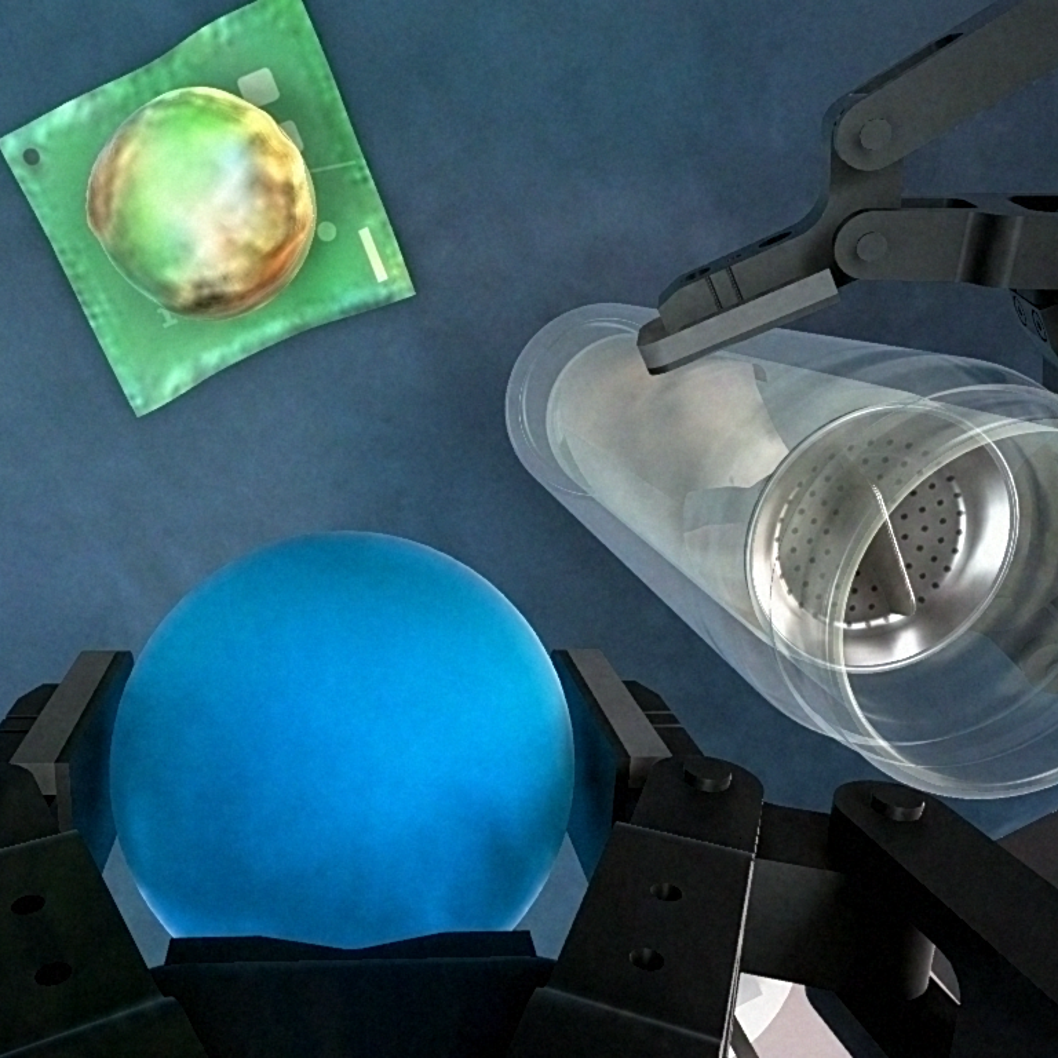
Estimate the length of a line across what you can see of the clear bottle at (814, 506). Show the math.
Actual size ≈ 6.2 cm
Opposite edges: (783, 713), (841, 337)
Apparent size = √((841 - 783)² + (713 - 337)²) = 380 px
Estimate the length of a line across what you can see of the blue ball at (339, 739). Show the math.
Actual size ≈ 5.7 cm
Opposite edges: (111, 739), (573, 739)
Apparent size = 573 - 111 = 462 px
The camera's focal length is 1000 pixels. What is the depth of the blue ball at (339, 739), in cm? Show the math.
Distance = focal length · actual size / apparent size = 1000 · 5.7 / 462 = 12.3 cm
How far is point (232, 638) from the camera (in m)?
0.12
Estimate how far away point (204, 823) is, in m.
0.11
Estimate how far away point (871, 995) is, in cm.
10.5
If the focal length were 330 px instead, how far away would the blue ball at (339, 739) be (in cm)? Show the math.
Distance = focal length · actual size / apparent size = 330 · 5.7 / 462 = 4.1 cm
